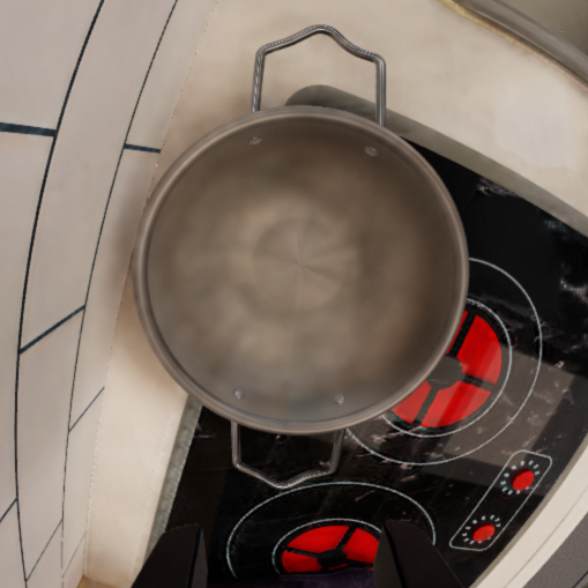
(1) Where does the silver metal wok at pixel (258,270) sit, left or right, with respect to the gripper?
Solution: left
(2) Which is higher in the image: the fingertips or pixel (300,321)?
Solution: pixel (300,321)
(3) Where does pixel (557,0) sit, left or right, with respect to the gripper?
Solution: right
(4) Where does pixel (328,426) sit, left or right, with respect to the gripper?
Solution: right
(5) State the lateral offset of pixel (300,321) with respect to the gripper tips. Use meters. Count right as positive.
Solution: 0.003
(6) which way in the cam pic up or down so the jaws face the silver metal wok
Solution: up
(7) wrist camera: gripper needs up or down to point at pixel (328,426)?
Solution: up
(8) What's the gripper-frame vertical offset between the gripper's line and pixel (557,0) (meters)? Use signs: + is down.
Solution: -0.227
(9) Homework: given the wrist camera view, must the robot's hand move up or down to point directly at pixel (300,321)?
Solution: up
